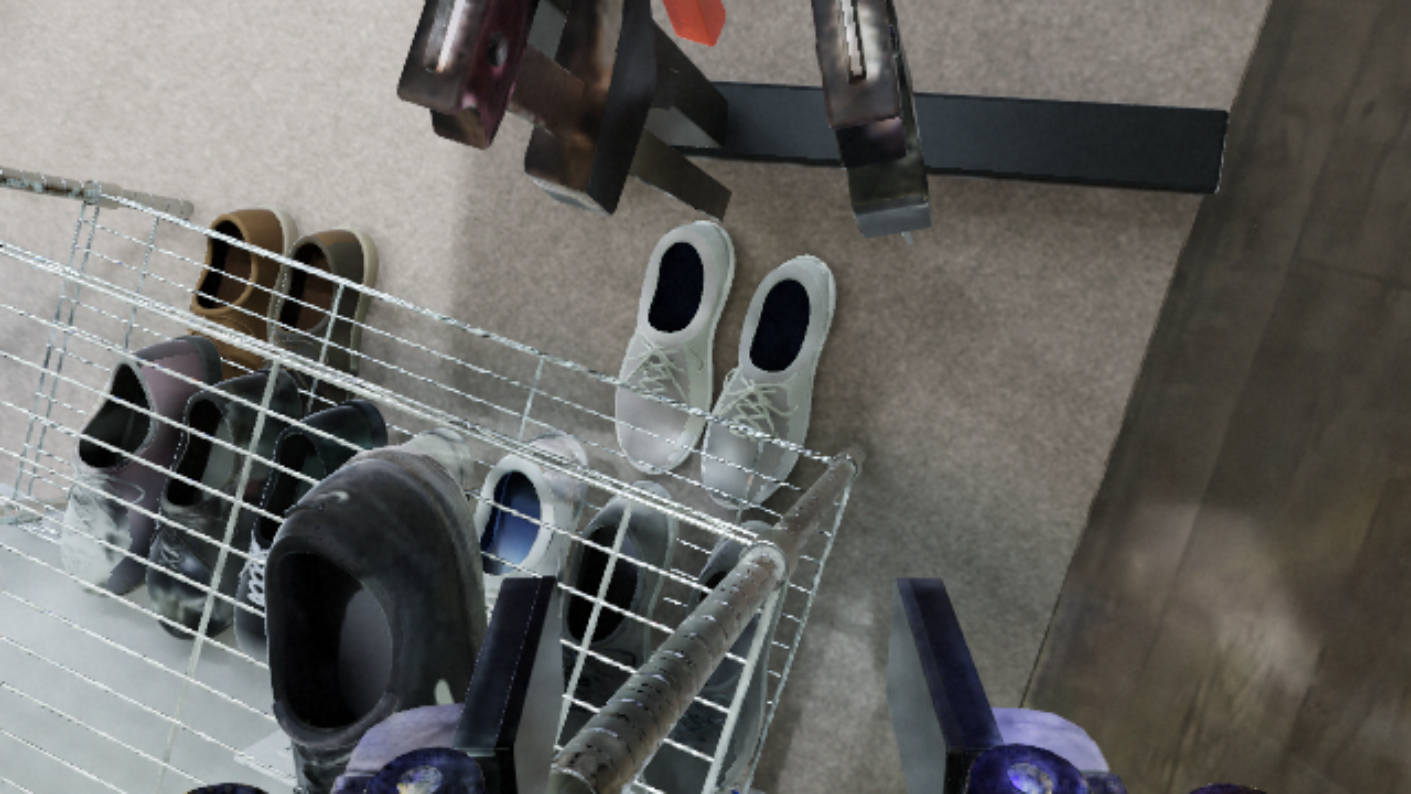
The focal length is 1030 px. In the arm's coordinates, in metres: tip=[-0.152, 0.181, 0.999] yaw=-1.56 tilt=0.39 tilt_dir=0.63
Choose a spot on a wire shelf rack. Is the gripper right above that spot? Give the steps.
Wire shelf rack: at (741, 592)
Spot straight below the gripper: (916, 384)
Error right in the picture ≈ -0.056 m
Error up in the picture ≈ -0.069 m
Picture right, in the arm's axes = (cos(yaw), sin(yaw)) = (cos(-1.56), sin(-1.56)) = (0.011, -1.000)
Picture up, in the arm's axes = (-sin(yaw), cos(yaw)) = (1.000, 0.011)
Move = error right * picture right + error up * picture up = -0.056 * (0.011, -1.000) + (-0.069) * (1.000, 0.011) = (-0.070, 0.055) m
New position = tip + move = (-0.152, 0.181) + (-0.070, 0.055) = (-0.222, 0.236) m
Distance to move = sqrt((-0.070)^2 + 0.055^2) = 0.089 m
Lined up (within 0.02 m)? 0.089 >= 0.02, so no
